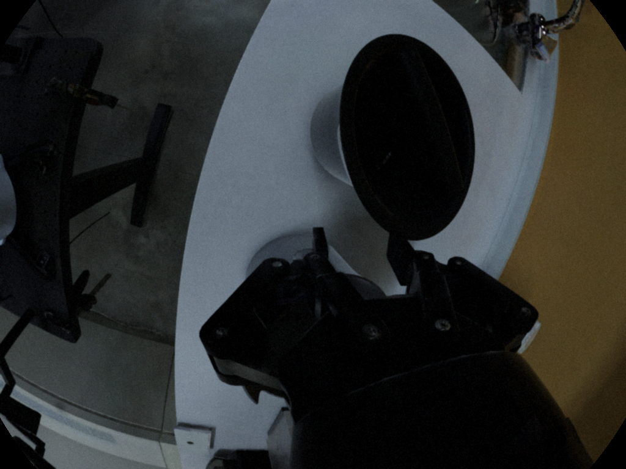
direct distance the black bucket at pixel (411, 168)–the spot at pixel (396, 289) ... 0.236 m
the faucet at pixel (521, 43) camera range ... 0.323 m
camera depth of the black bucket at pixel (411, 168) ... 0.283 m
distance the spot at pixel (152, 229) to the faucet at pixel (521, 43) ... 1.559 m
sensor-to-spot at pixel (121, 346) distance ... 1.000 m
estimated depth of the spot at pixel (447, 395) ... 0.031 m
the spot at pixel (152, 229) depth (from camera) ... 1.061 m
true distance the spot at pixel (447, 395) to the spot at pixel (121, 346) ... 1.570 m
